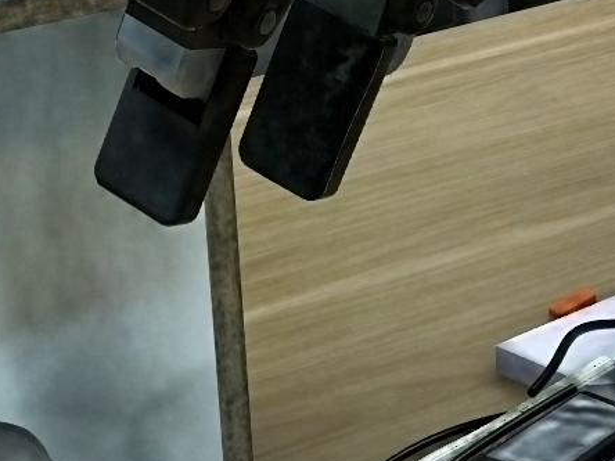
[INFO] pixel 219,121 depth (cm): 49
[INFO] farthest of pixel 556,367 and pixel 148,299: pixel 556,367
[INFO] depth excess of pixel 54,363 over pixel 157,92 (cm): 63
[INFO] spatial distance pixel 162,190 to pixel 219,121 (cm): 2
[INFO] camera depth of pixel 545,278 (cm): 142
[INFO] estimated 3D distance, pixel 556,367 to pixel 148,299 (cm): 26
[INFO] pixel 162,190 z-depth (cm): 50
